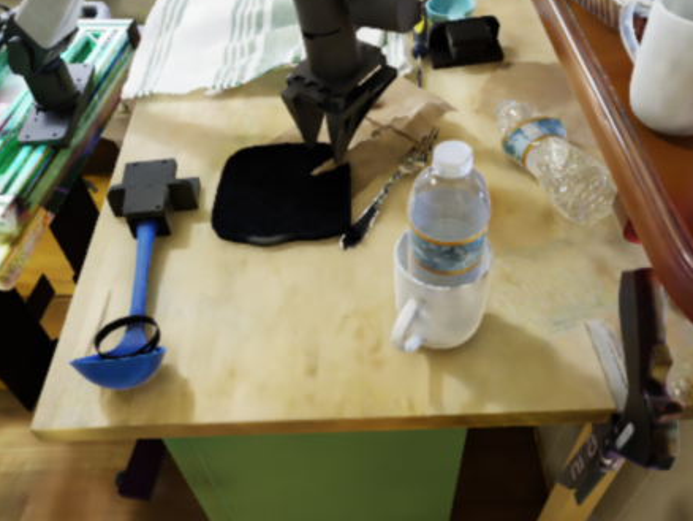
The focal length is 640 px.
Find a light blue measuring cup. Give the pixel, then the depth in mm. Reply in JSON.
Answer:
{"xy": [443, 11], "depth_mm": 1006}

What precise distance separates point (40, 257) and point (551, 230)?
1773 mm

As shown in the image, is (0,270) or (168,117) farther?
(168,117)

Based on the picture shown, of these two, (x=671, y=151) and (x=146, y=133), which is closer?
(x=671, y=151)

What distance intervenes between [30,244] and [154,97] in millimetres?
270

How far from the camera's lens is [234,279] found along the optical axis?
67.0 cm

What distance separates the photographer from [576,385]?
0.567m

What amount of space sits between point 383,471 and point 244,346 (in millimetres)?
404

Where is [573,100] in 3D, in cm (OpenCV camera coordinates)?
(29.2, -20.5, 84.4)

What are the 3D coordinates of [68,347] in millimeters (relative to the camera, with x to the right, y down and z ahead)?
(-278, 87, 620)

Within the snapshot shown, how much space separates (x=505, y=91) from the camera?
866 millimetres

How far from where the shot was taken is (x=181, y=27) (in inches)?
39.28

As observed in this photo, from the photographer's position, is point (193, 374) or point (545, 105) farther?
point (545, 105)

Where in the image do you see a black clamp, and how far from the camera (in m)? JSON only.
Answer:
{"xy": [646, 384], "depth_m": 0.496}

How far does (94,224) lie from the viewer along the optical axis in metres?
1.189

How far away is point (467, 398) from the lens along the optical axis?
563mm

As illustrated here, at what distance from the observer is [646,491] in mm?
952

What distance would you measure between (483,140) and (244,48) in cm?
40.1

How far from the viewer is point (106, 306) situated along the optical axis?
2.143ft
